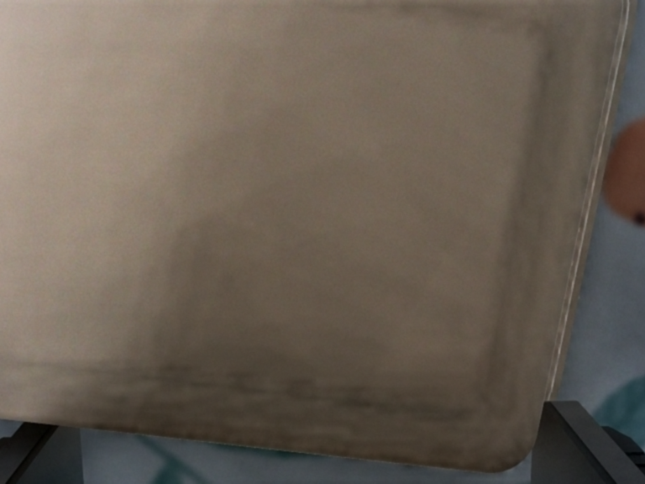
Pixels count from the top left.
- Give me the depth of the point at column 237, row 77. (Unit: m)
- Maybe 0.110 m.
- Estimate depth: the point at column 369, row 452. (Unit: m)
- The point at column 369, row 452 sits about 0.120 m away.
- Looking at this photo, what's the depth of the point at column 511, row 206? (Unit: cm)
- About 11.5 cm from the camera.
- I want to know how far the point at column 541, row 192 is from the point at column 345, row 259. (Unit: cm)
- roughly 3.1 cm
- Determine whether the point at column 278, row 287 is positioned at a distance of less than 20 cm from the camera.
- Yes
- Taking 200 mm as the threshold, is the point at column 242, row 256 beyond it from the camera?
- No
